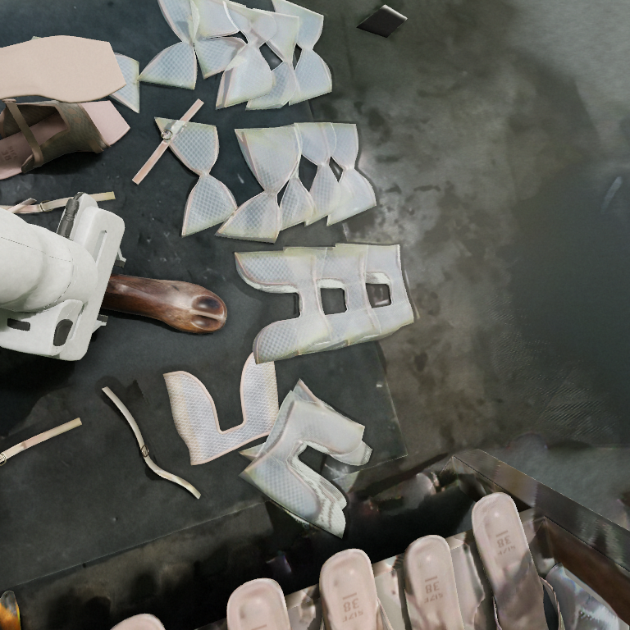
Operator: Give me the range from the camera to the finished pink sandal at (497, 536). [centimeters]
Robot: 37.6 cm.
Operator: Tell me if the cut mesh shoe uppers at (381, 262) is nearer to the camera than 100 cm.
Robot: Yes.
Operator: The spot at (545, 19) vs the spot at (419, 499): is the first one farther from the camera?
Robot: Yes.
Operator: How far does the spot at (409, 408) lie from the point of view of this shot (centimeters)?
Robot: 60.0 cm.
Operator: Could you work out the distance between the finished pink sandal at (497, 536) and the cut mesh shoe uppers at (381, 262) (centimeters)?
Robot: 45.3 cm.
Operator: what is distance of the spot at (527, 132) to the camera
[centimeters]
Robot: 67.8 cm.
